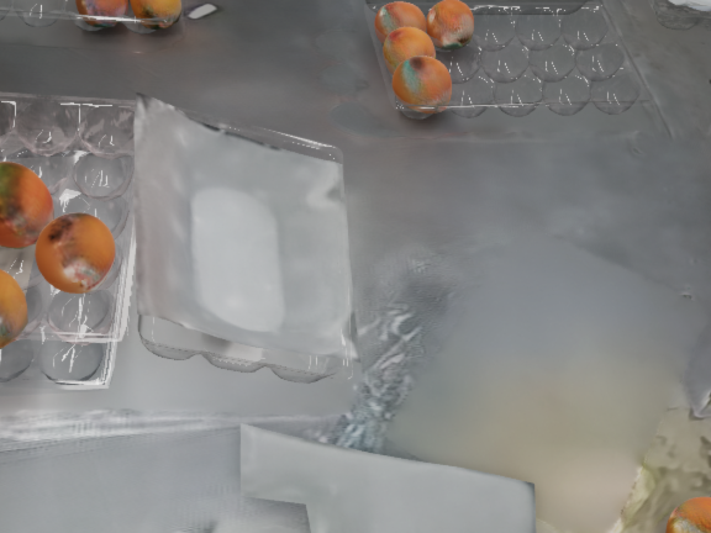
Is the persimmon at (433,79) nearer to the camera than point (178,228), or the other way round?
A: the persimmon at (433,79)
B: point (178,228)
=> B
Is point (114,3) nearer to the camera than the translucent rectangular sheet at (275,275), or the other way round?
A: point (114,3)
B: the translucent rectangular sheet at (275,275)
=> B
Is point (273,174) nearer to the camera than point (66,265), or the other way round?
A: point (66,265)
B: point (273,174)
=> A
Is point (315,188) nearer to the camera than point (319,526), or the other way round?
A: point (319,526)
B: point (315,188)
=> A
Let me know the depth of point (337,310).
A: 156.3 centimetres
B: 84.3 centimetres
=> B
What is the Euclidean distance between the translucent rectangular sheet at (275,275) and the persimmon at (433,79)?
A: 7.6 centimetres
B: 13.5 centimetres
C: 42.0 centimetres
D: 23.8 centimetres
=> D
